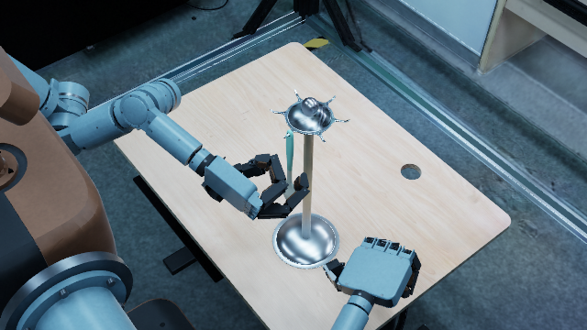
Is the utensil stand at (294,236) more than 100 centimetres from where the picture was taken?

yes

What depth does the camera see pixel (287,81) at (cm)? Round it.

Approximately 178 centimetres.

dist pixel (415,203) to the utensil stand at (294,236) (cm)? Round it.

Roughly 30 centimetres in a straight line.

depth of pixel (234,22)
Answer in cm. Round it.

The depth is 290 centimetres.

